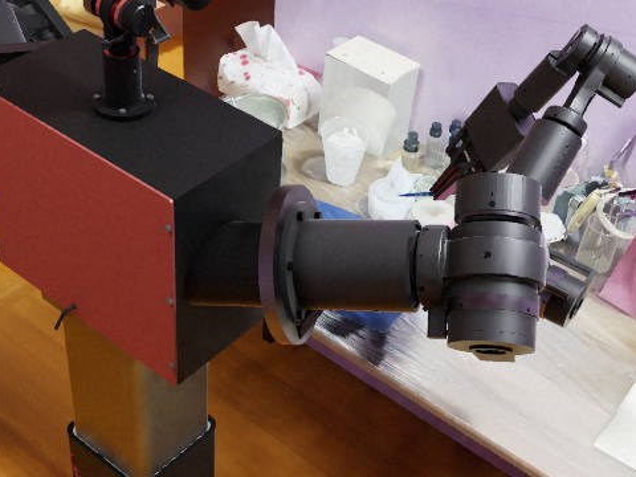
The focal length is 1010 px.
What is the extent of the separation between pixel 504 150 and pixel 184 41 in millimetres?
1140

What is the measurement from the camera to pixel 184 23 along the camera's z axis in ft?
7.769

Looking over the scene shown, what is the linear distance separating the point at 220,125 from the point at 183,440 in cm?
52.1

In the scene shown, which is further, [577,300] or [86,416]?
[86,416]

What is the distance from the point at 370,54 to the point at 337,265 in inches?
40.60

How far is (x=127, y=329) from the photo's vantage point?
3.752 feet

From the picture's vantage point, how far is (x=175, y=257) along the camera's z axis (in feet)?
3.338

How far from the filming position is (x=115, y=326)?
115.9 cm

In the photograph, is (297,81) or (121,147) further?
(297,81)

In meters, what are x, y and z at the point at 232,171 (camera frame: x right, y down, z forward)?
(-0.087, -0.068, 1.029)

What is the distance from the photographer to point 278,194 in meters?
1.017

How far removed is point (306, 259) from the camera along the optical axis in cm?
100.4

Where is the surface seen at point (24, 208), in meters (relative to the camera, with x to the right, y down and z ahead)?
(-0.338, -0.034, 1.165)

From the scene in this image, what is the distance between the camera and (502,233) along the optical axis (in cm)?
95.6

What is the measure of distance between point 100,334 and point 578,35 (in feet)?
2.421

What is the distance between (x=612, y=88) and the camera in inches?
53.86

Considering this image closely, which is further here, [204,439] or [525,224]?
[204,439]
